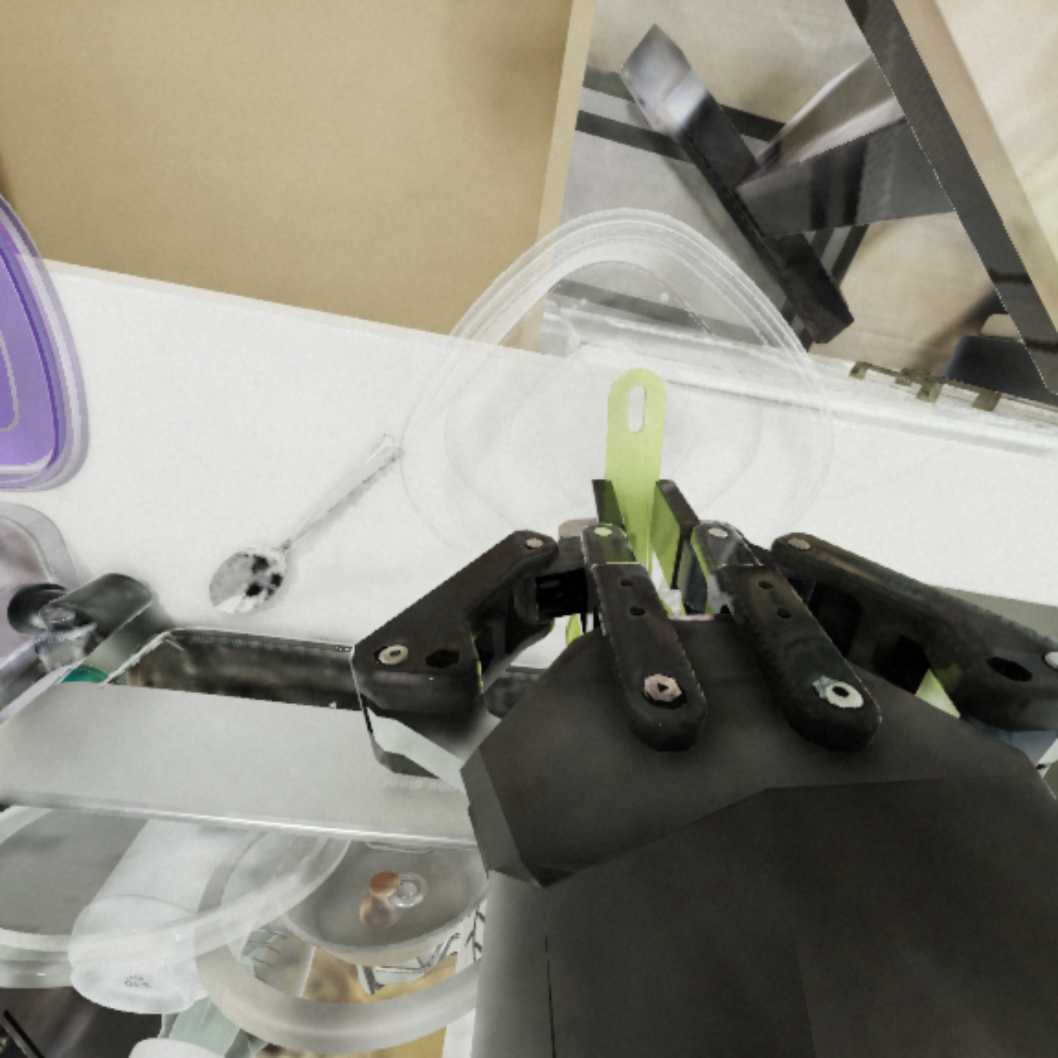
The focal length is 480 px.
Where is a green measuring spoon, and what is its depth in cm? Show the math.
Location: (629, 467)
Edges: (604, 468), (659, 473)
Size in the image = sqrt((659 - 604)^2 + (473 - 468)^2) = 55 px
Actual size: about 1.8 cm
Distance from the camera = focal length * actual size / size in the image = 480 * 1.8 / 55 = 15.7 cm
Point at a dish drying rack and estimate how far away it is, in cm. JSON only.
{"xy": [30, 763], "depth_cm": 21.6}
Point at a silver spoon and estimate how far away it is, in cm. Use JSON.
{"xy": [234, 594], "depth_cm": 30.4}
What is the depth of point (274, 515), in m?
0.282
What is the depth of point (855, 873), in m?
0.033
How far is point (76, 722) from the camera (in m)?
0.236
